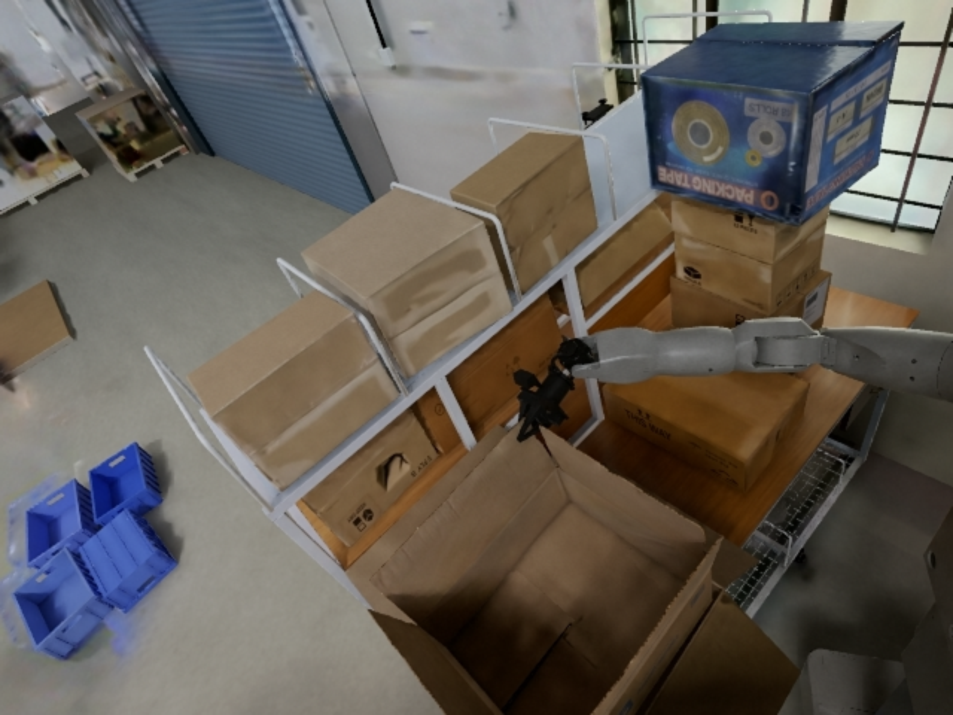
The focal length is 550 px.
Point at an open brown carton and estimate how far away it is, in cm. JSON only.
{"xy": [574, 556], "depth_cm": 125.6}
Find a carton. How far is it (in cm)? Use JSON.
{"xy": [271, 413], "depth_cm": 98.6}
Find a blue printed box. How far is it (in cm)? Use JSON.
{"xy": [800, 145], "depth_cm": 106.8}
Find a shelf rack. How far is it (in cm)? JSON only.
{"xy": [624, 198], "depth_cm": 147.9}
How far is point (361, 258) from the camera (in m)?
1.166
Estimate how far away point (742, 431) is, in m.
1.438
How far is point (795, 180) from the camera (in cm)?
112.4
